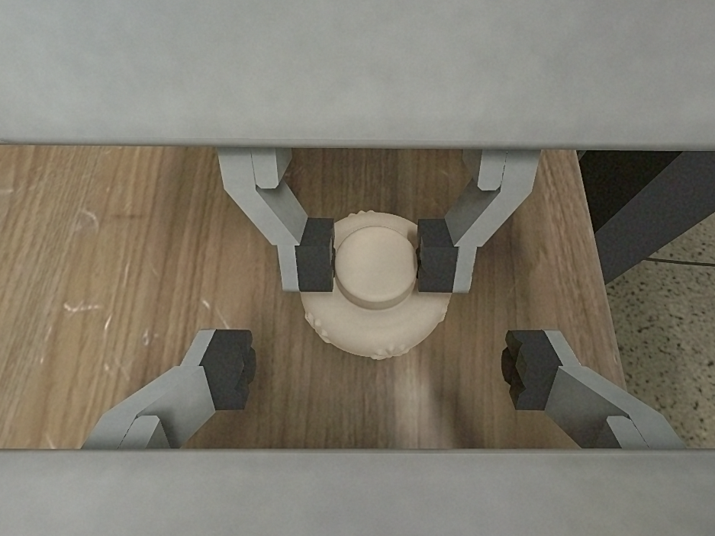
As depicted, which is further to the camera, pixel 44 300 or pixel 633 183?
pixel 633 183

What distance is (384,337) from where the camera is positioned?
0.430 ft

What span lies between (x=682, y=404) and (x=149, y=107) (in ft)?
4.304

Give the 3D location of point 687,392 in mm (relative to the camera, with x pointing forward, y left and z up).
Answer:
(1032, -823, -310)

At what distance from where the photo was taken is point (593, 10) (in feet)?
0.249

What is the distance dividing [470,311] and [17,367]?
0.242 metres

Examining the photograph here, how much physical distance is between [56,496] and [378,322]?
0.278ft

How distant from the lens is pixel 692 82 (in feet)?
0.267

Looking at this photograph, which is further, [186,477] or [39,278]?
[39,278]

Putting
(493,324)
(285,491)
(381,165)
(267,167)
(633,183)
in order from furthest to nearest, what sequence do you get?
(633,183) → (381,165) → (493,324) → (267,167) → (285,491)

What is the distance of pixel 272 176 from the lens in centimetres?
10.3

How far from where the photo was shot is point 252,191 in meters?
0.106

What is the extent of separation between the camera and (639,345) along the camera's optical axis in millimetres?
1080

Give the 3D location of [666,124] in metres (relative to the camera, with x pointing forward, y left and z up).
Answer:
(0.086, -0.065, 0.030)

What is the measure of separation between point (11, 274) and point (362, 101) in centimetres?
25.9

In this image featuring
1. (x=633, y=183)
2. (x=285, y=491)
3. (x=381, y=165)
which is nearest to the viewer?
(x=285, y=491)

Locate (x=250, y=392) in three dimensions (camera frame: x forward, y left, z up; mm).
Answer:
(218, 55, -64)

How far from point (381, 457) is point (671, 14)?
99 mm

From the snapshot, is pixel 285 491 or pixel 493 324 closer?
pixel 285 491

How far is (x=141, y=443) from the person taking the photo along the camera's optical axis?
0.303 ft

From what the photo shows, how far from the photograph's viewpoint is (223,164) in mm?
102

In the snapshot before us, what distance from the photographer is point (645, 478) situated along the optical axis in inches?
2.94

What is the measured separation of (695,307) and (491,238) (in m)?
1.207
